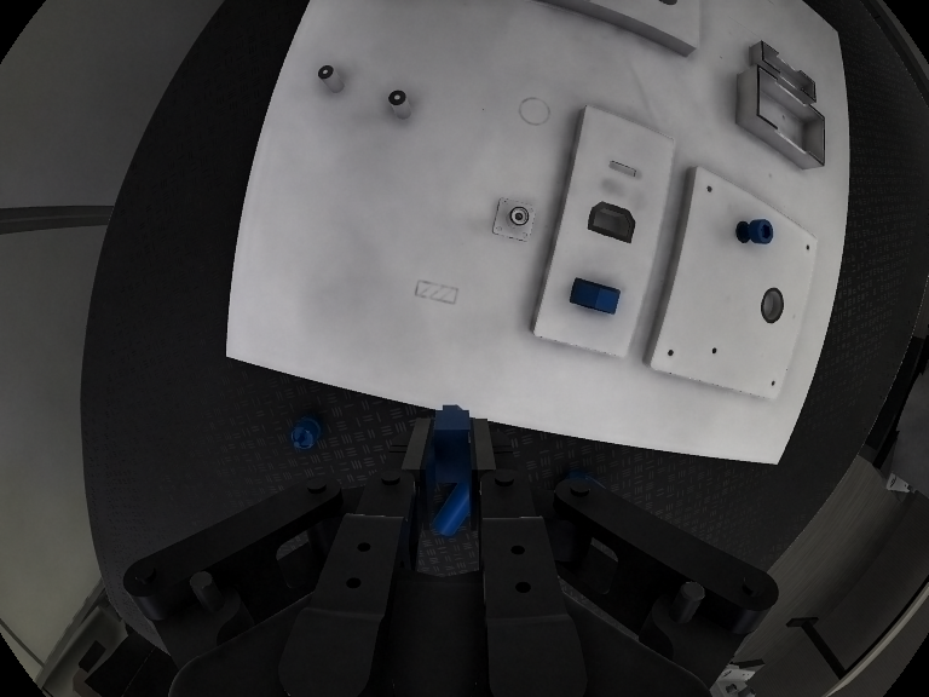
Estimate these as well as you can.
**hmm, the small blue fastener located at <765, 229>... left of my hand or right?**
Easy: right.

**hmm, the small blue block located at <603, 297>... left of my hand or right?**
Easy: right.

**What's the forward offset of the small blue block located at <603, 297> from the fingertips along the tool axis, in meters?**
Around 0.037m forward.

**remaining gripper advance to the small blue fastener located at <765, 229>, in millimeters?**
The small blue fastener located at <765, 229> is 39mm ahead.

